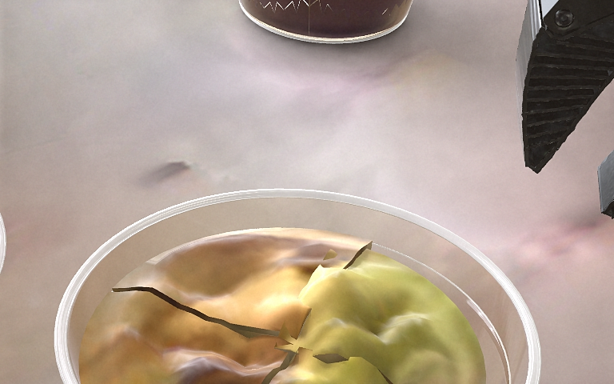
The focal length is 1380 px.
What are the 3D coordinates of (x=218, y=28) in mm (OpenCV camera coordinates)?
(-48, -89, 757)

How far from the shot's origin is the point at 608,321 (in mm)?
568

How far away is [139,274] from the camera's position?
0.450 m

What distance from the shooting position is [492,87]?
2.369ft

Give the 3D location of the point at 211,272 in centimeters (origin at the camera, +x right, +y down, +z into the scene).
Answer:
(-3.1, 2.6, 45.4)

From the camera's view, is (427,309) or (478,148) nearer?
(427,309)

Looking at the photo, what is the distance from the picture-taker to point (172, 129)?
2.194ft

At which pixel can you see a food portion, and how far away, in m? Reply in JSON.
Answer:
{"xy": [366, 303], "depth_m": 0.441}

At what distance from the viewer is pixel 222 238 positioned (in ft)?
1.533

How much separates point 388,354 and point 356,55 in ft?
1.119

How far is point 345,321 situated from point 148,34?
1.169 feet

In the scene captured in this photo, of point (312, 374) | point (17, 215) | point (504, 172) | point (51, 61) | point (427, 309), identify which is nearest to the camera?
point (312, 374)

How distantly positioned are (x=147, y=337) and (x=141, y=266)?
0.128ft

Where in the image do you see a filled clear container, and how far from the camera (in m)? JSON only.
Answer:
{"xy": [308, 18], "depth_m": 0.737}

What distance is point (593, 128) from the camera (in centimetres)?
69.5

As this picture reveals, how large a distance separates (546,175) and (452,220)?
0.063m

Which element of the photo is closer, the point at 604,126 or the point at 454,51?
the point at 604,126

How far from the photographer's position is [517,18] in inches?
31.07

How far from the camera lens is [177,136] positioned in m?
0.664
